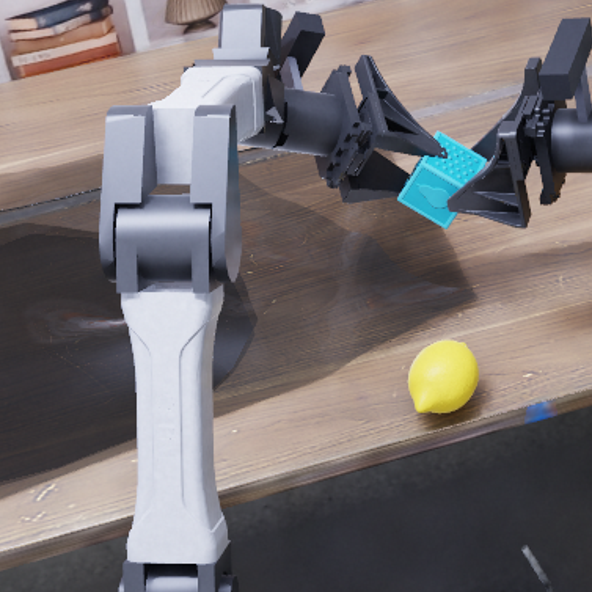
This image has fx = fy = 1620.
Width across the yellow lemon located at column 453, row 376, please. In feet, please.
0.2 feet
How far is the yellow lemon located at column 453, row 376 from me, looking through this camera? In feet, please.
4.7 feet
